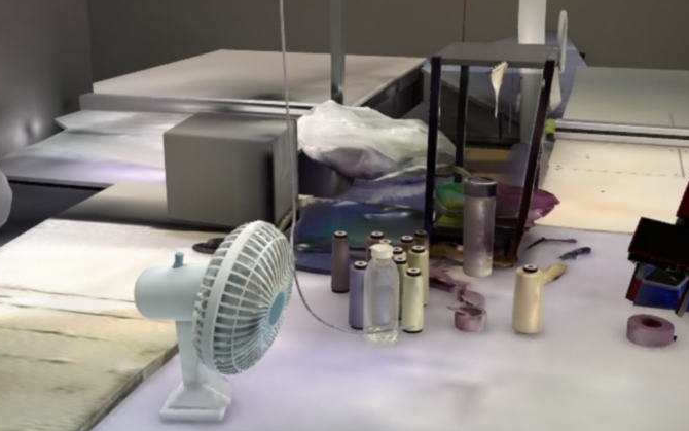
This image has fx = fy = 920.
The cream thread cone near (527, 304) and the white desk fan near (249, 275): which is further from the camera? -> cream thread cone
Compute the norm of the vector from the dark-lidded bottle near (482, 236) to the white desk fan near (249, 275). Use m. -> 0.84
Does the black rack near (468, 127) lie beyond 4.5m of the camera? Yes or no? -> No.
